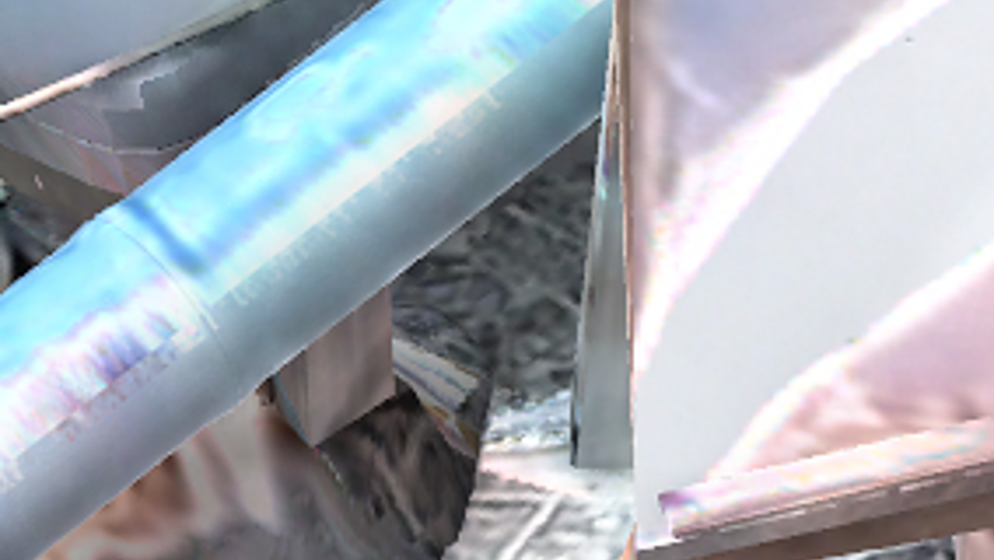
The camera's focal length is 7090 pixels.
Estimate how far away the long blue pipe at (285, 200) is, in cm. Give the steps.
Actual size: about 7.3 cm
Opposite edges: (224, 119), (363, 301)
Size in the image = sqrt((363 - 224)^2 + (301 - 119)^2) = 229 px
Distance from the camera = focal length * actual size / size in the image = 7090 * 7.3 / 229 = 226.0 cm
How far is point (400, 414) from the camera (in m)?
2.342
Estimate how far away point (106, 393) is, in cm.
221.6
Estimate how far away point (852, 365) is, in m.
2.084
